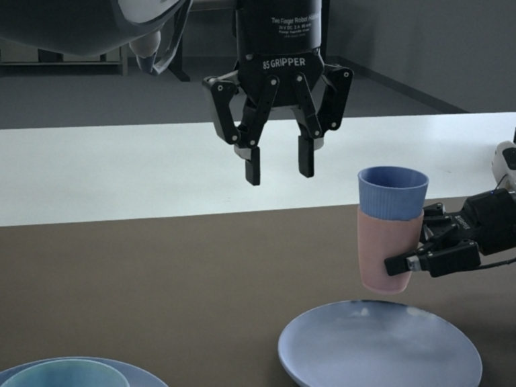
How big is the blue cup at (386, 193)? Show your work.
Actual size ≈ 7.7 cm
Edge pixels: (358, 193), (425, 193)
Size in the image = 425 - 358 = 67 px
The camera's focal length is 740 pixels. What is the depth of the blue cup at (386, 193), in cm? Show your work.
Distance from the camera = focal length × actual size / size in the image = 740 × 7.7 / 67 = 85.0 cm
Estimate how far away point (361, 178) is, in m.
0.894
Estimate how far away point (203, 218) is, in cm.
123.2
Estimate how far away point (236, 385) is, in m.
0.787
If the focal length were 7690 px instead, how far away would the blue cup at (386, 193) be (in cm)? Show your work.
Distance from the camera = focal length × actual size / size in the image = 7690 × 7.7 / 67 = 883.8 cm
